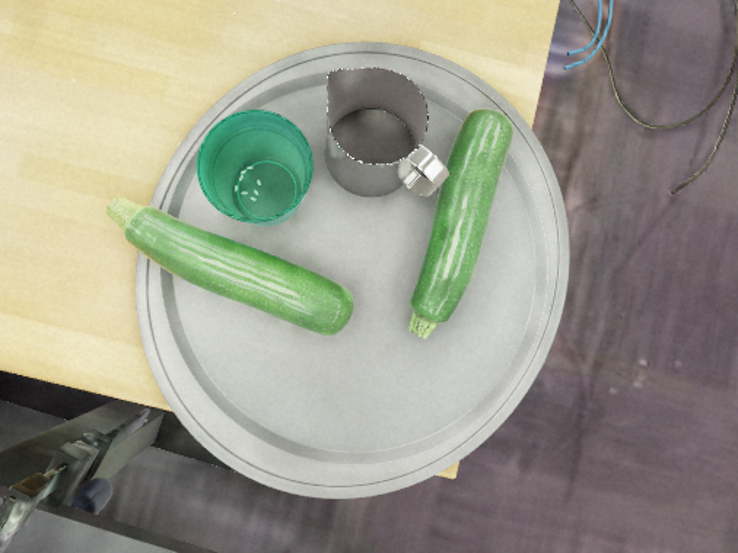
What width must the gripper clear to close on the dark green cup, in inches? Leave out the unit.
=> 3.0
Kindly provide the distance between the green vegetable at pixel (487, 130) and the jug at pixel (371, 114). Answer in inches. Leave out the unit.
=> 3.8
What is the depth value of the jug, in inches? Leave out the unit.
=> 18.0
